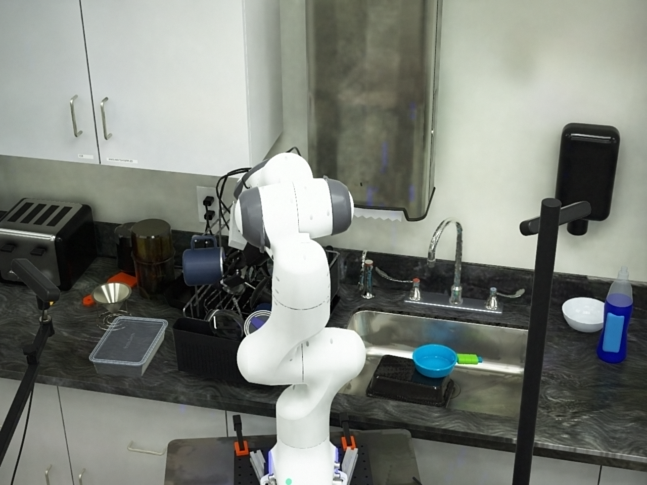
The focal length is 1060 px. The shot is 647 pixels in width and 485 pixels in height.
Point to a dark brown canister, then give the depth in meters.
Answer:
[152,283], 2.961 meters

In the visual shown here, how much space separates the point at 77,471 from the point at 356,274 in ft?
3.089

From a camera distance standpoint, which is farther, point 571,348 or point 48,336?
point 571,348

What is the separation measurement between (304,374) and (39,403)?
3.353 ft

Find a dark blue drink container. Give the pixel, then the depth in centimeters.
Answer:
[202, 268], 254.8 centimeters

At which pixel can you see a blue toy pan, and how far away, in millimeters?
(426, 359), 2867 millimeters

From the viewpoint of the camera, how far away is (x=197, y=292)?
2680 mm

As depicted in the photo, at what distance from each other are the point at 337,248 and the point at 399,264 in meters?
0.182

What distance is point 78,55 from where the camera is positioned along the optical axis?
100.91 inches

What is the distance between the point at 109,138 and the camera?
265.7 centimetres

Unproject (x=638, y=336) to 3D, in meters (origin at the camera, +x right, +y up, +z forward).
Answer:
(0.836, -0.249, 2.817)

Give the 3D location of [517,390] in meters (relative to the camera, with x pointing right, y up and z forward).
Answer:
(0.522, -0.398, 2.851)

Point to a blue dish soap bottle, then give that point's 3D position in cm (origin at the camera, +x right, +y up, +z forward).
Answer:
[614,338], at (73.2, -24.2, 267.2)

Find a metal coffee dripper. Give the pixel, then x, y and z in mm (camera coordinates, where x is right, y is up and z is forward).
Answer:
(111, 292), at (-578, -137, 2898)

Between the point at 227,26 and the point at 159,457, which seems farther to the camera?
the point at 159,457

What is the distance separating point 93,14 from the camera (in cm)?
250.1

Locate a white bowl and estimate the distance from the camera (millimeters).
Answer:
(581, 308), 2893 millimeters

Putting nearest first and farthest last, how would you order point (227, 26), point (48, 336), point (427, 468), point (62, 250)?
point (48, 336), point (227, 26), point (427, 468), point (62, 250)

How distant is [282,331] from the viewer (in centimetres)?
201.5

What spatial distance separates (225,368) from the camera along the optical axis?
2.606m

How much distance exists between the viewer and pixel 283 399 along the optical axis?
2174 millimetres

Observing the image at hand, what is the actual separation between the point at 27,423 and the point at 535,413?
1.039 m

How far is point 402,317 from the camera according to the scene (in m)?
2.941
